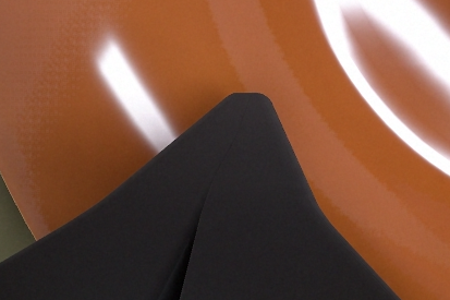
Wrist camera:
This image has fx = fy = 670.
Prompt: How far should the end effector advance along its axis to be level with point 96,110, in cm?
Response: Something like 1.5 cm.

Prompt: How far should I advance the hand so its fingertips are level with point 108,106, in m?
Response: Something like 0.016 m.

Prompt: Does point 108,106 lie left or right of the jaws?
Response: For point 108,106, it's left.

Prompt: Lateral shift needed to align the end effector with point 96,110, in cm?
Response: 2.4 cm to the left, more or less.

